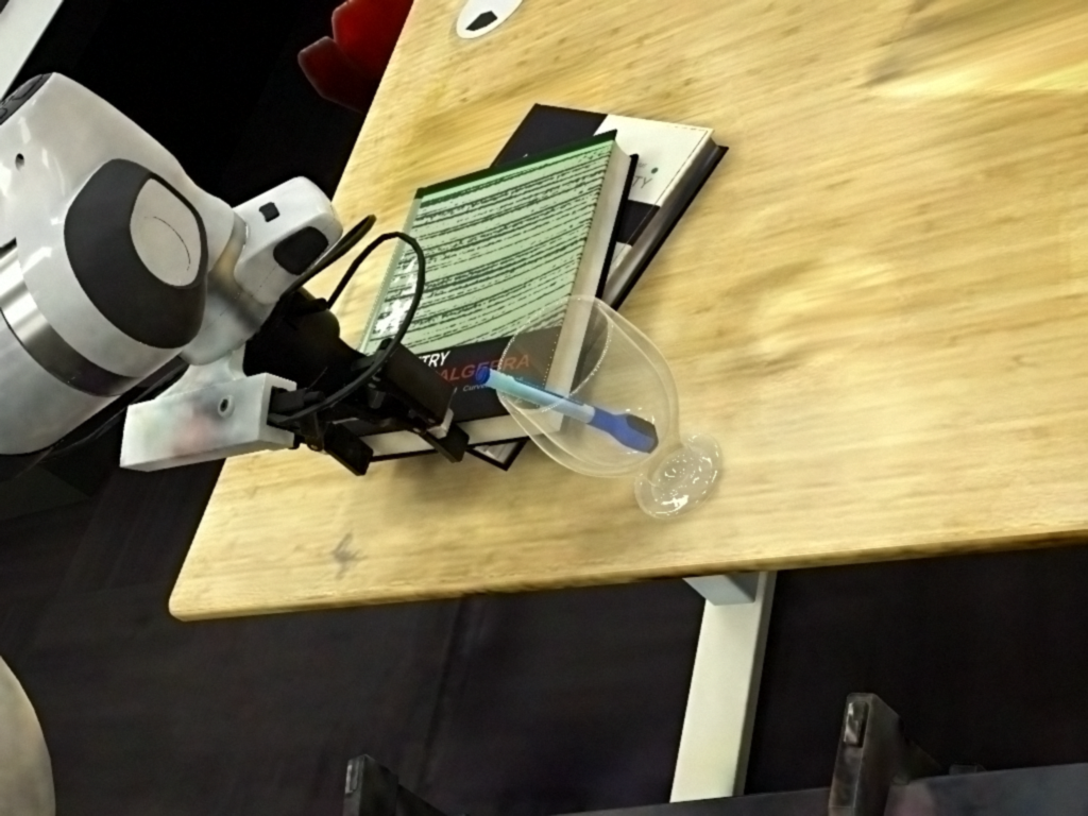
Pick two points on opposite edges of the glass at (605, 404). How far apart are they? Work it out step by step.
Physical span ~ 15.0 cm
Opposite edges: (524, 323), (703, 502)
Span in pixels = sqrt((703 - 524)**2 + (502 - 323)**2) = 253 px
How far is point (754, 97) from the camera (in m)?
0.960
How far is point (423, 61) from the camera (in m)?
1.327
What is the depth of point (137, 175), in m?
0.666
